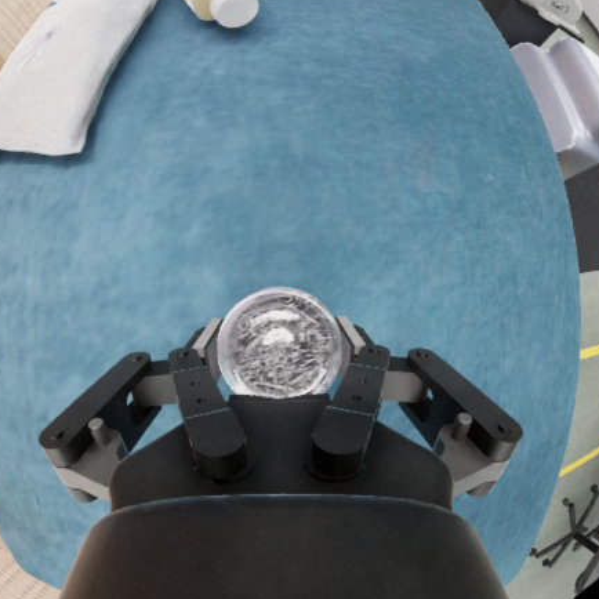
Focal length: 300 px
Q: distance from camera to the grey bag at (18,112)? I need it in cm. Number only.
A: 15.2
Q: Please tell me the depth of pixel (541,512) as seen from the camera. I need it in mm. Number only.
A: 198
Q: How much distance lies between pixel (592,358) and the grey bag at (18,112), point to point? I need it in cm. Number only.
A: 206.6
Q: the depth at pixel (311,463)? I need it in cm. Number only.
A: 6.1
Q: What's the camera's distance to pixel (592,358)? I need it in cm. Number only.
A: 102.0
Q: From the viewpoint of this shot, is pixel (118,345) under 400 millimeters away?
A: yes
